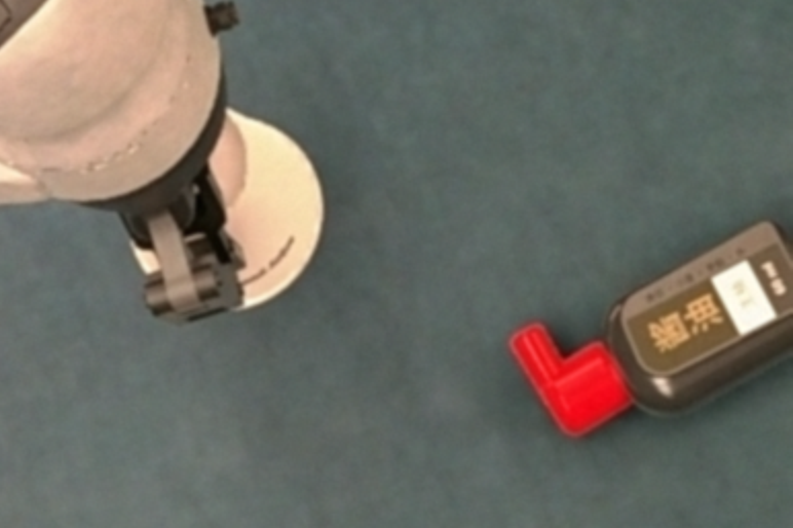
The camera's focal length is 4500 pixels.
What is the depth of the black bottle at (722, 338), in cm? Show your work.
Physical size ~ 4.9 cm
Edges: (681, 263), (745, 381)
Size in the image = sqrt((745 - 681)**2 + (381 - 263)**2) = 134 px
Depth = focal length * physical size / size in the image = 4500 * 4.9 / 134 = 164.6 cm
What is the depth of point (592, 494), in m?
1.69
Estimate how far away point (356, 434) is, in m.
1.71
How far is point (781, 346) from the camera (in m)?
1.66
